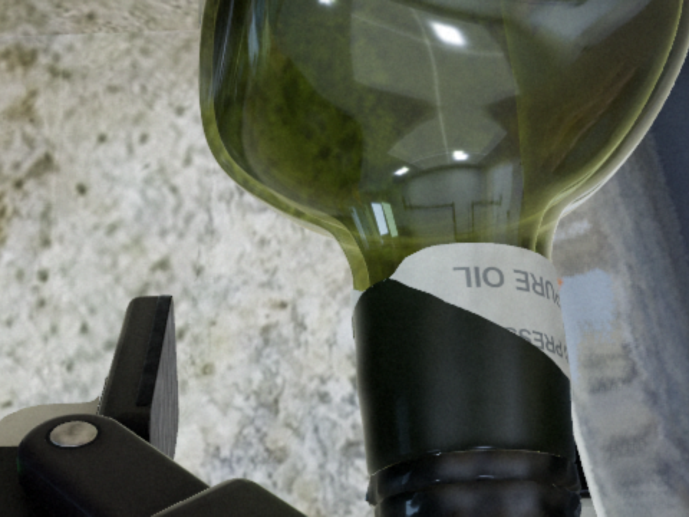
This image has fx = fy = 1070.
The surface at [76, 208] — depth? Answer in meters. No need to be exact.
About 0.48 meters.
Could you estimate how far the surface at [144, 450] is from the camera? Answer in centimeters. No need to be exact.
Estimated at 11 centimeters.
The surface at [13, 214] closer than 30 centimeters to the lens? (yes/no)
no
